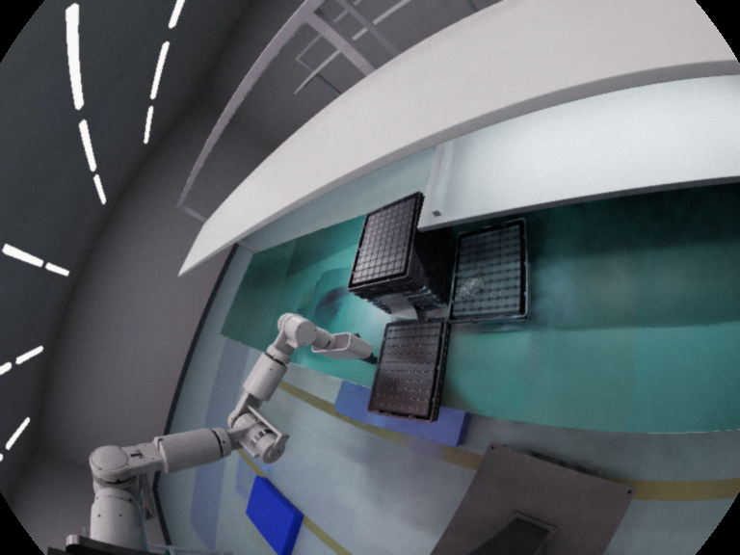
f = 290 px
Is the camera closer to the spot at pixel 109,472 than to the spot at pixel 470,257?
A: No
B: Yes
B
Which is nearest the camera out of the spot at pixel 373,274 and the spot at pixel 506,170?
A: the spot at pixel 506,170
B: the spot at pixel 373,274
A
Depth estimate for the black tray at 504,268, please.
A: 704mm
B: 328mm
A
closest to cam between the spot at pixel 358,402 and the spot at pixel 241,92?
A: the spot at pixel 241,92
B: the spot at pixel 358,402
A
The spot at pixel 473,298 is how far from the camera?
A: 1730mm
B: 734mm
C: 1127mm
B
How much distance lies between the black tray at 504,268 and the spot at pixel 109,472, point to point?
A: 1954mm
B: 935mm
B
